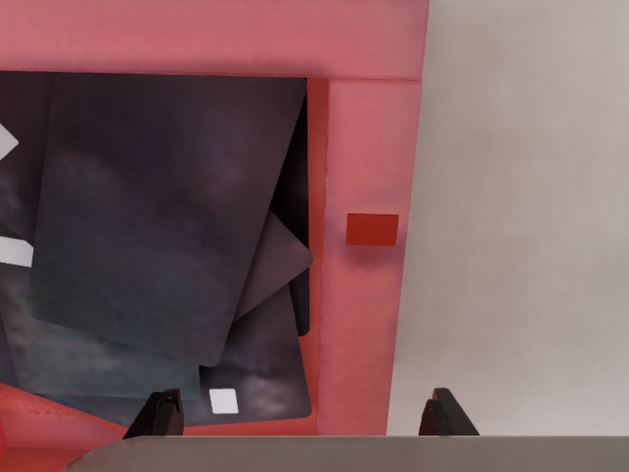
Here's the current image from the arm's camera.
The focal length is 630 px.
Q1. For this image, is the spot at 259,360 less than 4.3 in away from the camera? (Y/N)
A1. N.

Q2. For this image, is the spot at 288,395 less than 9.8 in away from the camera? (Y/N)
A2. Y.

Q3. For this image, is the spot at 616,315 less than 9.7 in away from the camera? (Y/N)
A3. Y.

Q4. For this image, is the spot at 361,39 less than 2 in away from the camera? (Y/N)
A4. N.

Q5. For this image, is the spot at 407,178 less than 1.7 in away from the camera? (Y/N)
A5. N.

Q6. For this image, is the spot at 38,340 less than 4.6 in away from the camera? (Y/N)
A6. N.

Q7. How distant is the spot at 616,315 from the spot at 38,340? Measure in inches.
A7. 6.4 in.

